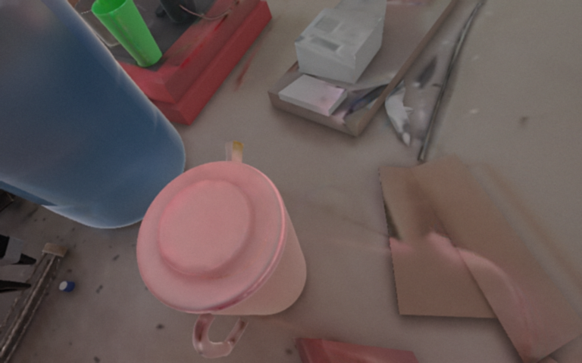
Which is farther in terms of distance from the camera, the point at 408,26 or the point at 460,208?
the point at 408,26

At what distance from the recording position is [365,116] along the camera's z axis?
0.57m

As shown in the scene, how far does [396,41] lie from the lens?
0.64 metres

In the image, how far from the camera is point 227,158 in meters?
0.33

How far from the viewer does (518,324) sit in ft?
1.26

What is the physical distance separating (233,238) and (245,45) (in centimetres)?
65.2

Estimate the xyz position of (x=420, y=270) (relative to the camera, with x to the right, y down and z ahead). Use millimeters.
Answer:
(193, 133, 436)

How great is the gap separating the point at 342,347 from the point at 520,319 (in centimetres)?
24.2

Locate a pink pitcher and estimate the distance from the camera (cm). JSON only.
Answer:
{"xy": [259, 303], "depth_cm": 29.5}

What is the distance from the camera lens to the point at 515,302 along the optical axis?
0.39m

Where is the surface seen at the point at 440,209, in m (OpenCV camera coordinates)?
(0.238, 0.045, 0.464)

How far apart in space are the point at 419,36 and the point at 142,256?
67.4cm

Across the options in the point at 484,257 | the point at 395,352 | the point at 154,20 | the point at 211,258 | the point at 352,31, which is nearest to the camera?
the point at 211,258

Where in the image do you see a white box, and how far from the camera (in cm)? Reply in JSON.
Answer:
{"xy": [337, 42], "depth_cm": 55.7}

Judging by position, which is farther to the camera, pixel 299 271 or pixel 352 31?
pixel 352 31

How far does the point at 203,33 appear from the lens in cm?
66.2

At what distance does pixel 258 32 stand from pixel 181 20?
0.20 metres

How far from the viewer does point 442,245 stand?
0.45 meters

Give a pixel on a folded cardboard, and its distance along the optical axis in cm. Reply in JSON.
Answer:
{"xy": [456, 224], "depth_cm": 44.9}

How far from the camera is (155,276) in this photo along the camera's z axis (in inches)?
10.31

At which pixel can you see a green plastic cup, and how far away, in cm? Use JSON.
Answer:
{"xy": [112, 13], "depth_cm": 52.8}

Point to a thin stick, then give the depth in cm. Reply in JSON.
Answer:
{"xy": [459, 40], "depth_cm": 65.1}
